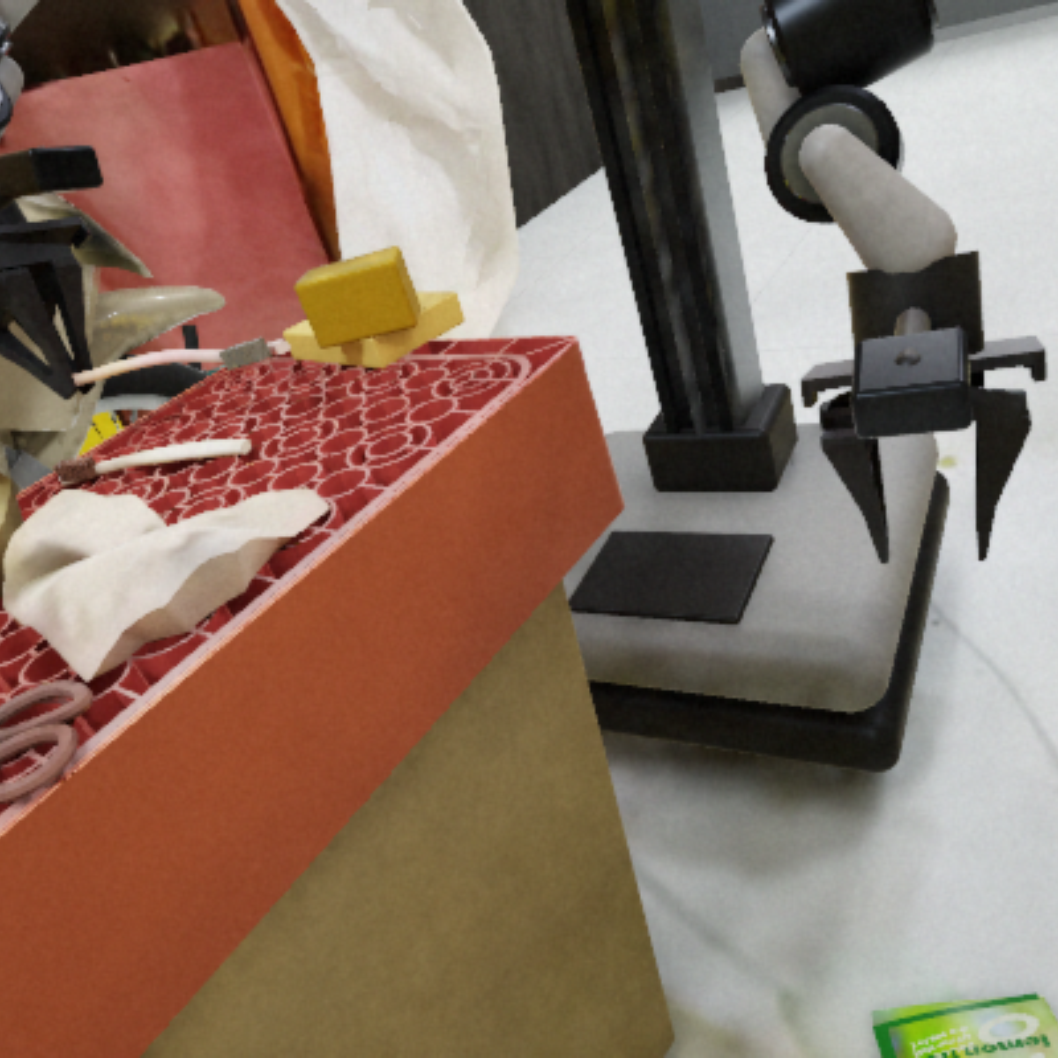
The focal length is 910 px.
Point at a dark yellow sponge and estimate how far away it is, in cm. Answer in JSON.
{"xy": [350, 289], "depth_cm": 54.2}
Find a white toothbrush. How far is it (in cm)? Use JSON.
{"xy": [191, 450], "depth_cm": 51.8}
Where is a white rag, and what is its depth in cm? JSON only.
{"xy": [112, 588], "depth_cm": 37.3}
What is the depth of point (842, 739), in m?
0.88
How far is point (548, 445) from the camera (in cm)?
49.7
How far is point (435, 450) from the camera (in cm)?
44.0
